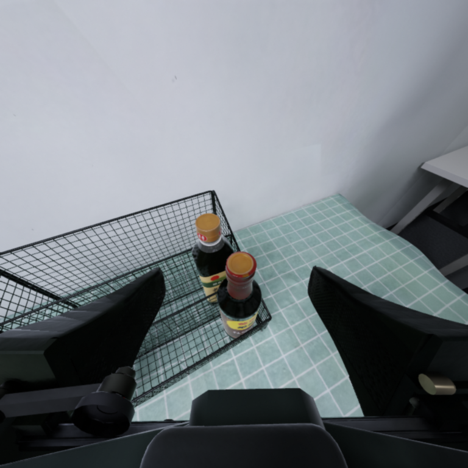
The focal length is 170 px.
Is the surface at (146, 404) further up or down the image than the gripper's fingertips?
down
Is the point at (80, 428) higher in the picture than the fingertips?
no
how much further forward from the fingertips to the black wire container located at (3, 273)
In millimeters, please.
127mm
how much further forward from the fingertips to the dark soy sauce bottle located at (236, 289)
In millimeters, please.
60mm
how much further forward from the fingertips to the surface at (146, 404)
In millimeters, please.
90mm
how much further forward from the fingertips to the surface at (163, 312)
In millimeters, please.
227mm
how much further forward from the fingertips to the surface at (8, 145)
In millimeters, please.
157mm
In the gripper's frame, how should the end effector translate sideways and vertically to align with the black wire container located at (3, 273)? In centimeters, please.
left: 34.9cm, then down: 7.5cm
